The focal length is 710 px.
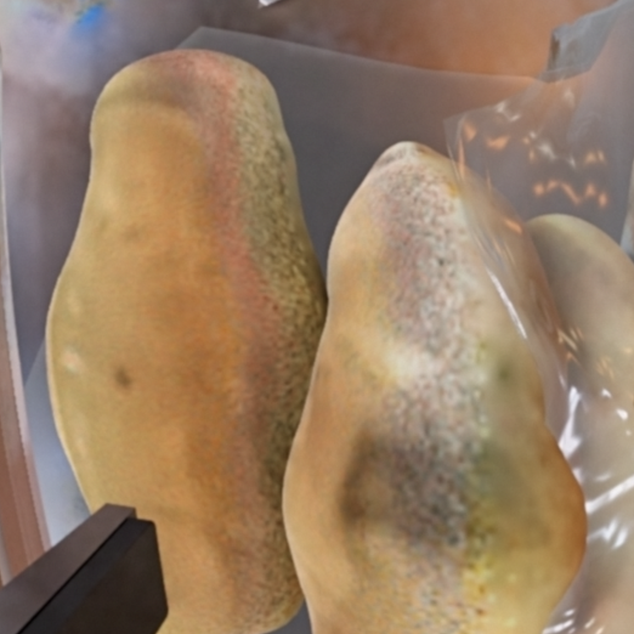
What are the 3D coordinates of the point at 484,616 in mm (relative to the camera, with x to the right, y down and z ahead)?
(22, 45, 97)

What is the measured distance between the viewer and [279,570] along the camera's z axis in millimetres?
145

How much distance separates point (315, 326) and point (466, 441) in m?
0.057

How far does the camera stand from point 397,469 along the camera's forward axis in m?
0.106

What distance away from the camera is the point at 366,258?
0.422ft

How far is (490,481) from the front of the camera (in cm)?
9.9

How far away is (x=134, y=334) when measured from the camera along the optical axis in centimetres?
14.2

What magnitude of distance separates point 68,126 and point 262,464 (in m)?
0.118

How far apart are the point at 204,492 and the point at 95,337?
0.038 metres

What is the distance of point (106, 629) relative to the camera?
68 mm

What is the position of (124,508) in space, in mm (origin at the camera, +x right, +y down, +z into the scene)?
(-24, 24, 84)

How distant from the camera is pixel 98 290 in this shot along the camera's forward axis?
146 mm

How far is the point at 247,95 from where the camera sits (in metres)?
0.161

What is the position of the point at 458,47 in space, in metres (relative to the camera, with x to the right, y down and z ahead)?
(0.040, -0.076, 0.187)

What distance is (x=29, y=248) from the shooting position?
0.194m

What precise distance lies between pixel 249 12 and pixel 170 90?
2.27 inches

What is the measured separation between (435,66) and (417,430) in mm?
120

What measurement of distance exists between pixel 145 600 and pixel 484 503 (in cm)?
4.8
